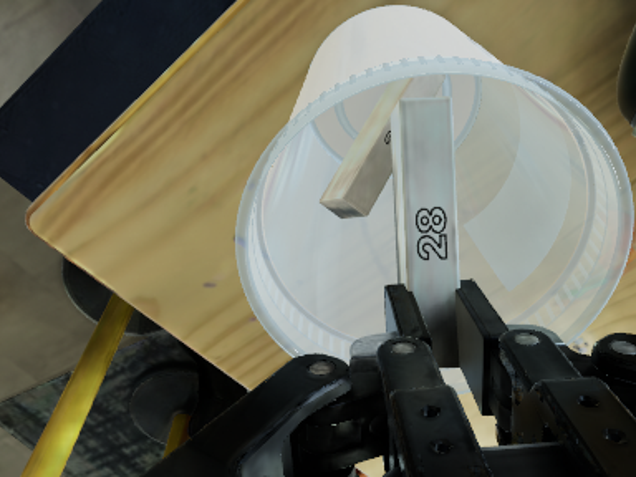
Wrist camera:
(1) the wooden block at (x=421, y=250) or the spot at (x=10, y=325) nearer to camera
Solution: The wooden block at (x=421, y=250).
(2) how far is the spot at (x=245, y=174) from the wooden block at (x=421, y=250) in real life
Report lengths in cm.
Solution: About 16.6 centimetres.
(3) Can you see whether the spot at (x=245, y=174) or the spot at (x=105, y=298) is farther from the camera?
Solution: The spot at (x=105, y=298).
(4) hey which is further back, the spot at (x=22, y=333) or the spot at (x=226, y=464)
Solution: The spot at (x=22, y=333).
